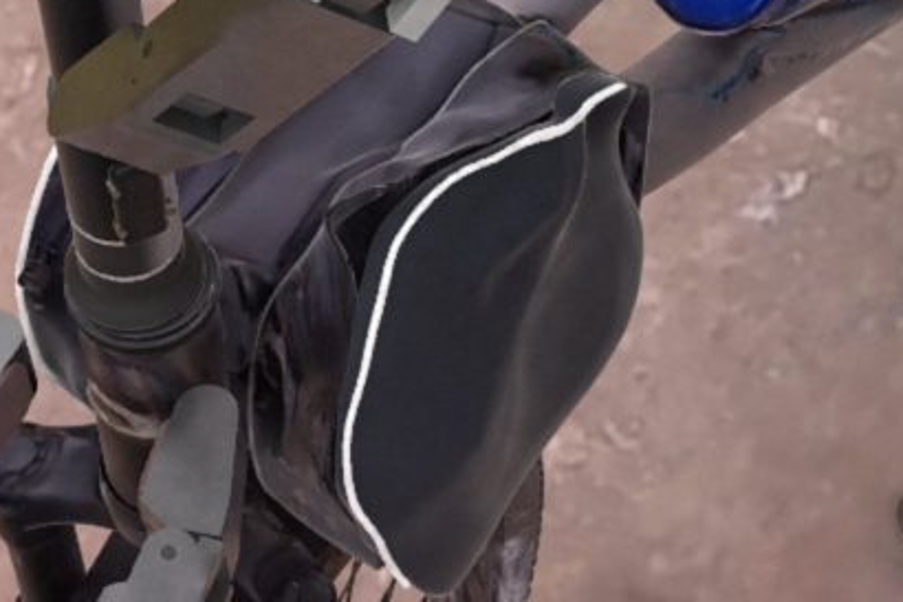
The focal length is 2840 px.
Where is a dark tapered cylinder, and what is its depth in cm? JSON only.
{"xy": [157, 287], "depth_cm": 89.3}
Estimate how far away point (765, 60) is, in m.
1.279
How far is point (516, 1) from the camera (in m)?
1.048
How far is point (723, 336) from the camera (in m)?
1.738
